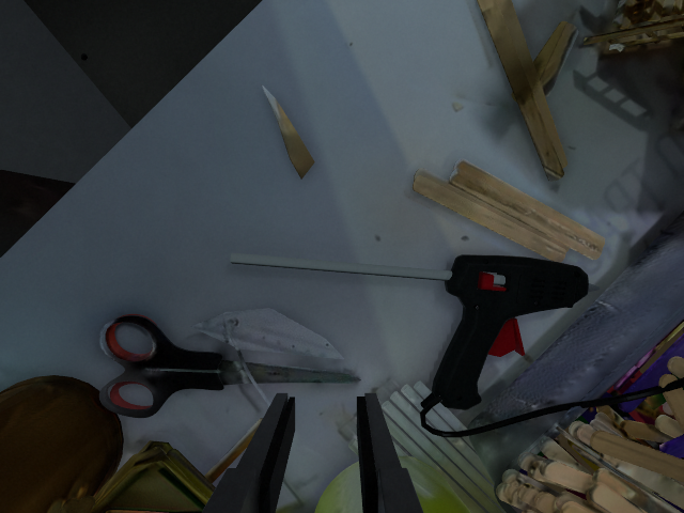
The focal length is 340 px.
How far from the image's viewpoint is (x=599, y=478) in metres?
0.18

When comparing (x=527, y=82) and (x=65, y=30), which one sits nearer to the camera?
(x=527, y=82)

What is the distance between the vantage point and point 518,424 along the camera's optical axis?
21.9 centimetres

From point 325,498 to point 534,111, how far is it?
0.30 m

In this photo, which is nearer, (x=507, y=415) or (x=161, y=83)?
(x=507, y=415)

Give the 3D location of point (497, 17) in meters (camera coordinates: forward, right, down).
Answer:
(0.229, 0.104, -0.160)

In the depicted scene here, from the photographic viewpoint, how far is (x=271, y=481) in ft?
0.27

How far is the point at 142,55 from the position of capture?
20.74 inches

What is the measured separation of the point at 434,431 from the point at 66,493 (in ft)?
0.71

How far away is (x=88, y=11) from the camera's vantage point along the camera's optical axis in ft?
1.69

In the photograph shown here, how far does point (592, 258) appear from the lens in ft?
0.81

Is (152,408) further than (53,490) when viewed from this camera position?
Yes

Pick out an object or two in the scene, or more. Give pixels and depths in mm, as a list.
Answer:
- black hot glue gun [525,279]: 226 mm

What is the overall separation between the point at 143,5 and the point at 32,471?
0.62 m

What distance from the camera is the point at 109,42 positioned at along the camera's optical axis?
52.2 cm

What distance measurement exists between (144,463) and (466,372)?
0.692 feet

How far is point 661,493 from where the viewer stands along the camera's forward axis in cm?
18.1

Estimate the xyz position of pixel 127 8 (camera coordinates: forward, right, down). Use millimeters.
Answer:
(520, -325, -377)
